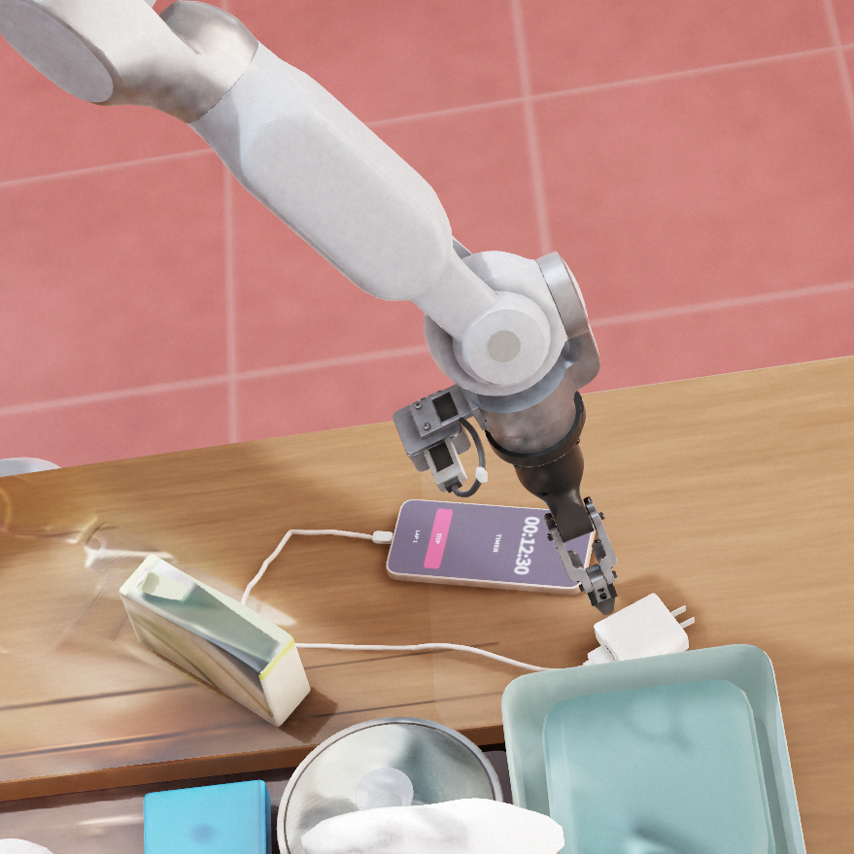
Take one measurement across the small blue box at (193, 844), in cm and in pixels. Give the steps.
Physical size: about 9.8 cm
Endpoints: (143, 848), (270, 838)
Size in the image = sqrt((270 - 143)^2 + (848 - 838)^2) = 127 px
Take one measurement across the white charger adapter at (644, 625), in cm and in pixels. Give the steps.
Physical size: about 7.6 cm
Endpoints: (595, 633), (694, 618)
Size in the image = sqrt((694 - 595)^2 + (633 - 618)^2) = 100 px
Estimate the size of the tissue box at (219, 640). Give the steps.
Physical size: about 16.7 cm
Endpoints: (125, 582), (306, 694)
Size in the image = sqrt((306 - 125)^2 + (694 - 582)^2) = 213 px
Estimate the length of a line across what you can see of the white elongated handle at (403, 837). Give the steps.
Physical size: about 17.5 cm
Endpoints: (301, 837), (563, 838)
Size in the image = sqrt((563 - 301)^2 + (838 - 837)^2) = 262 px
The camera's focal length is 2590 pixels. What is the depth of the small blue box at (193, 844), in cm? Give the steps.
Depth = focal length * physical size / size in the image = 2590 * 9.8 / 127 = 199.9 cm
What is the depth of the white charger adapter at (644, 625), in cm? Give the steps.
Depth = focal length * physical size / size in the image = 2590 * 7.6 / 100 = 196.8 cm
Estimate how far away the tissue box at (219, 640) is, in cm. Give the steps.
Depth = focal length * physical size / size in the image = 2590 * 16.7 / 213 = 203.1 cm
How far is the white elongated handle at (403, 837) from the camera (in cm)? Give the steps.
Depth = focal length * physical size / size in the image = 2590 * 17.5 / 262 = 173.0 cm
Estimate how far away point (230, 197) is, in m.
3.372
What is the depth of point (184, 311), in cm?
326.6
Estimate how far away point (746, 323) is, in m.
3.067
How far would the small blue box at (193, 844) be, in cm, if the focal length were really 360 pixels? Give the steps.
Depth = focal length * physical size / size in the image = 360 * 9.8 / 127 = 27.8 cm
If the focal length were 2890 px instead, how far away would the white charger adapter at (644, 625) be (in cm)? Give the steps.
Depth = focal length * physical size / size in the image = 2890 * 7.6 / 100 = 219.6 cm
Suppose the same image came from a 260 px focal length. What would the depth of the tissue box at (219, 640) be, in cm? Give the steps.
Depth = focal length * physical size / size in the image = 260 * 16.7 / 213 = 20.4 cm
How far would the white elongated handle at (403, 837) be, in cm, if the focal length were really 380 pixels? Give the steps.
Depth = focal length * physical size / size in the image = 380 * 17.5 / 262 = 25.4 cm
